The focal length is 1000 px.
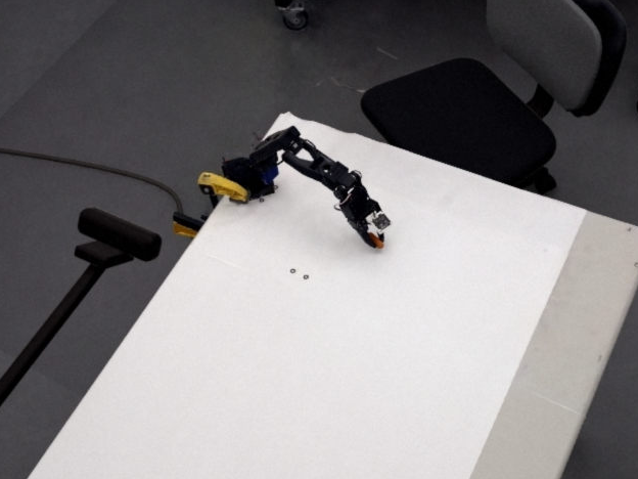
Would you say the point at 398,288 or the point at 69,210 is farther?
the point at 69,210

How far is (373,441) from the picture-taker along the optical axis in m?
1.88

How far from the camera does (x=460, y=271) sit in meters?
2.09

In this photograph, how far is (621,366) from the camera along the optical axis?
2948 mm

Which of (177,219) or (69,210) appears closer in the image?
(177,219)

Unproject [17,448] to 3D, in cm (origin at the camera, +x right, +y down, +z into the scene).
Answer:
(-90.2, 62.6, 297.4)

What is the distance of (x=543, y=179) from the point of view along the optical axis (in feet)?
10.87

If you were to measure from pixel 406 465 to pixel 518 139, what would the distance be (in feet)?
4.13

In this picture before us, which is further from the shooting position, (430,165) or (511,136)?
(511,136)

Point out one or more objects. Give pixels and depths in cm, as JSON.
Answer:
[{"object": "chair", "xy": [487, 134], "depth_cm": 283.9}]

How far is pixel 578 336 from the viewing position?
1.97 m

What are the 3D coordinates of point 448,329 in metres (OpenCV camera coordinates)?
(0.259, 0.179, 2.010)

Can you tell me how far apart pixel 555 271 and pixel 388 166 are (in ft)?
1.48

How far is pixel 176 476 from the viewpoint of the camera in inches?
74.00

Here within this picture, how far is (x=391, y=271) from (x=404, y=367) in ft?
0.75

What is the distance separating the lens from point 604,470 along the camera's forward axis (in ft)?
9.09

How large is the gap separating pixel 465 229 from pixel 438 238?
2.50 inches

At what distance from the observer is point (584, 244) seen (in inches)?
82.61
